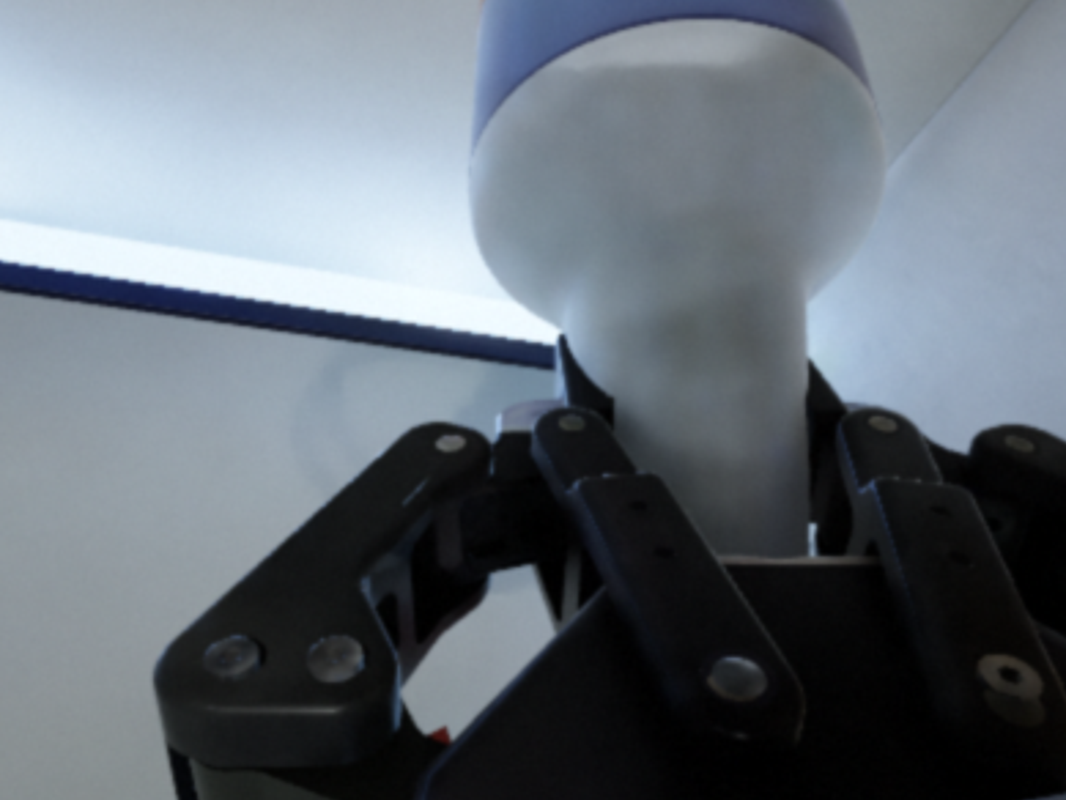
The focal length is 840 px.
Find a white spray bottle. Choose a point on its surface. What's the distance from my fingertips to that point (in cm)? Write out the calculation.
Where the fingertips would meet: pixel (673, 371), depth ≈ 17.5 cm
White spray bottle: pixel (744, 86), depth ≈ 13.9 cm
Ahead = object depth − fingertip depth = 13.9 − 17.5 = -3.6 cm
Right of the fingertips ≈ 0.7 cm
Down from the fingertips ≈ -4.6 cm
Distance = √(ahead² + right² + down²) = √((-3.6)² + 0.7² + (-4.6)²) = 5.9 cm
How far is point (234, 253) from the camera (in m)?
0.48
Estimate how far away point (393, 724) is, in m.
0.08
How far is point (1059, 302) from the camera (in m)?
0.31
